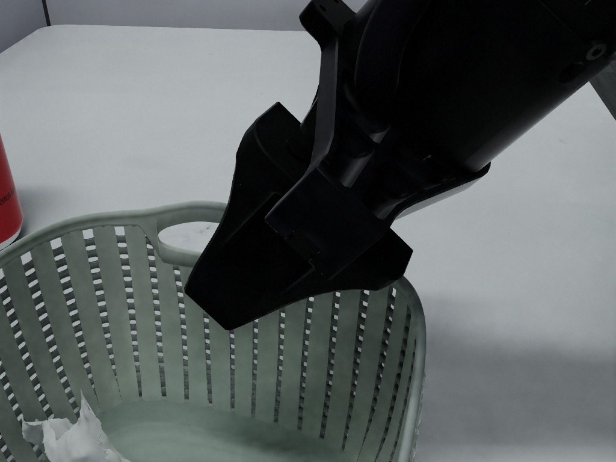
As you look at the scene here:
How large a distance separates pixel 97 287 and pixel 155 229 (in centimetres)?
3.6

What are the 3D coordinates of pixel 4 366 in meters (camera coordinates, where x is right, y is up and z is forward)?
(-0.109, -0.048, 0.243)

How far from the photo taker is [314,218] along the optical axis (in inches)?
5.60

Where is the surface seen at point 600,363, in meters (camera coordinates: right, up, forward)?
(0.138, -0.063, 0.322)

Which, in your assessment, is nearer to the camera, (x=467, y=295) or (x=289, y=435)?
(x=289, y=435)

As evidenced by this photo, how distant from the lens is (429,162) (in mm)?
176

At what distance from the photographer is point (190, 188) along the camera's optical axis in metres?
0.468

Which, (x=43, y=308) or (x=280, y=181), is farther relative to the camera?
(x=43, y=308)

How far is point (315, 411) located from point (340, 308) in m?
0.050

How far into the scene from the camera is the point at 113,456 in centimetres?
23.3

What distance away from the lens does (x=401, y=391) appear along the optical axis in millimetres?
225

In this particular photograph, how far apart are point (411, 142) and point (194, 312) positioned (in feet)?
0.429

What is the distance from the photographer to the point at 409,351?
21.6cm

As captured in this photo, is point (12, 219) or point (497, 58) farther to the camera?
point (12, 219)

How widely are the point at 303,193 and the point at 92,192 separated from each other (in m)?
0.355

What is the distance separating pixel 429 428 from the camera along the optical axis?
289 millimetres

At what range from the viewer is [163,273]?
0.263 m
